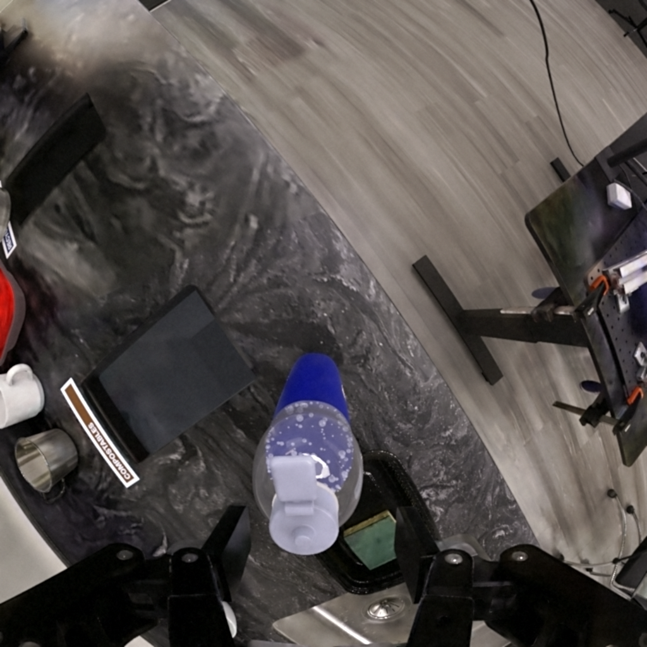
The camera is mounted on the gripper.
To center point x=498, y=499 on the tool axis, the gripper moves 26.3cm to the right and 15.3cm down.
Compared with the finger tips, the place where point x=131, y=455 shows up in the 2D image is higher.
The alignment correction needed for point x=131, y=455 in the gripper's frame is 27.5cm to the left and 7.9cm down.
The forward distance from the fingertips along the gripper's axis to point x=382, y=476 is 28.0cm.
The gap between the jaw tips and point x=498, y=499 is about 42.1cm.
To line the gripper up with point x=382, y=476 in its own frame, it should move 7.7cm to the right and 8.8cm down.
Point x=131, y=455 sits 39.9cm from the gripper's fingertips.
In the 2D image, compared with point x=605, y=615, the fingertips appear higher.
